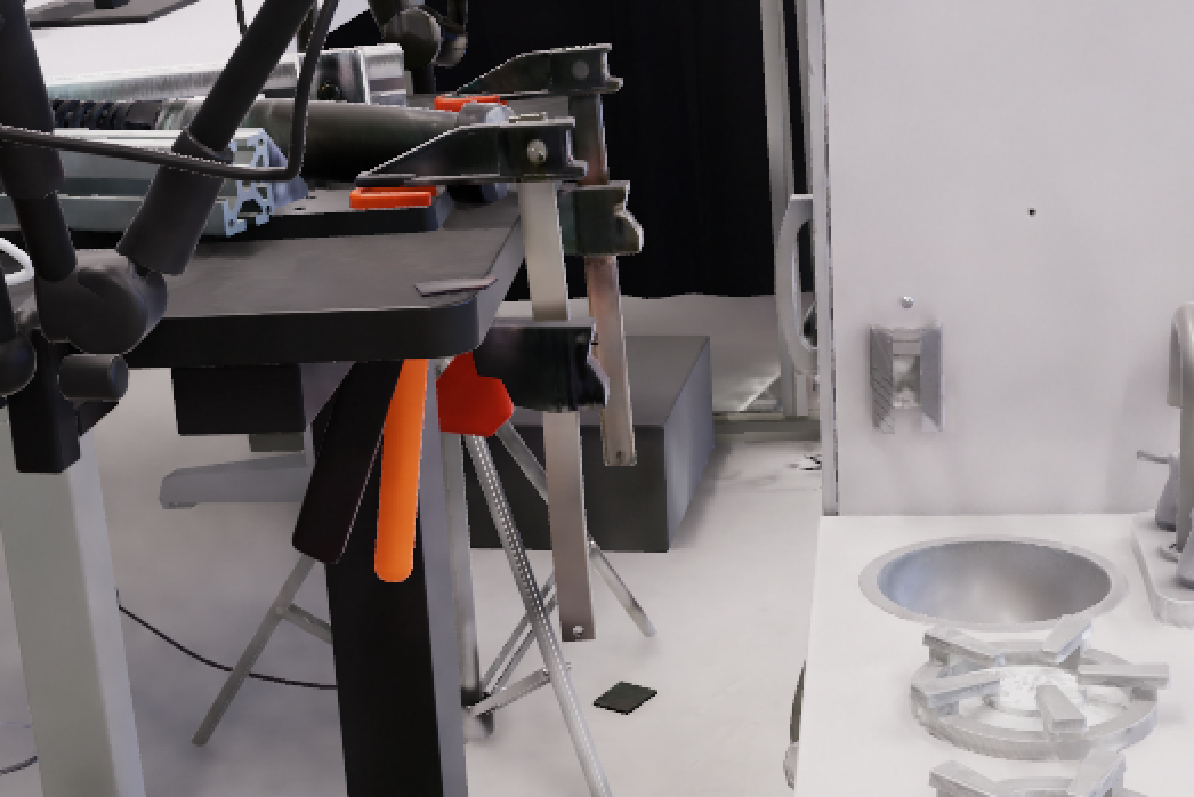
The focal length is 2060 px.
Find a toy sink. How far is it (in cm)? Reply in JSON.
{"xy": [946, 569], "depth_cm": 136.7}
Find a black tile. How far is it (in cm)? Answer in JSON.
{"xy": [633, 695], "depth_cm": 218.6}
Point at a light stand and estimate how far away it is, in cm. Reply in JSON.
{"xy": [462, 574], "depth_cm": 207.3}
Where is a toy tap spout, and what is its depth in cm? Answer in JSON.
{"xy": [1186, 325], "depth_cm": 125.3}
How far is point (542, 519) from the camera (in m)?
2.612
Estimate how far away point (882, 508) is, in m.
1.425
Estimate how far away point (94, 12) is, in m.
2.196
